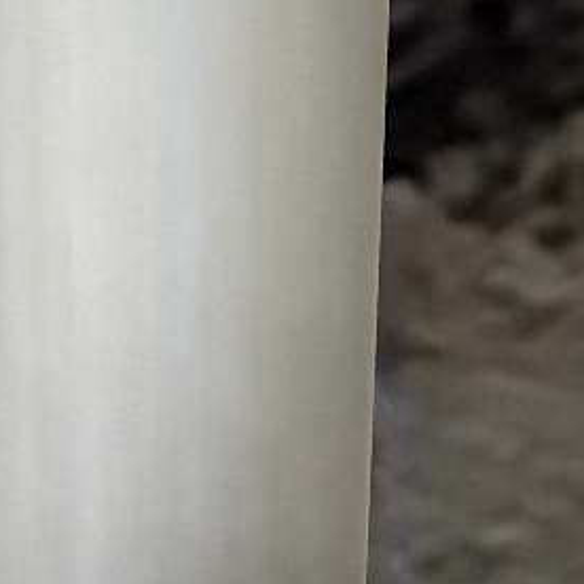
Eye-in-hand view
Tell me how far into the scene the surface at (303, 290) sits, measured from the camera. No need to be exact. 6 cm
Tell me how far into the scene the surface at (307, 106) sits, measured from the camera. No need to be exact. 6 cm
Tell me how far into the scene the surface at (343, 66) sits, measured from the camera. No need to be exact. 6 cm
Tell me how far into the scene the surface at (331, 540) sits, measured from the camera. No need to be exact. 7 cm
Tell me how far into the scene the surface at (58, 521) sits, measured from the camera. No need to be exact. 6 cm
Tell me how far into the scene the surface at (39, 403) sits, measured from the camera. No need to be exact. 6 cm
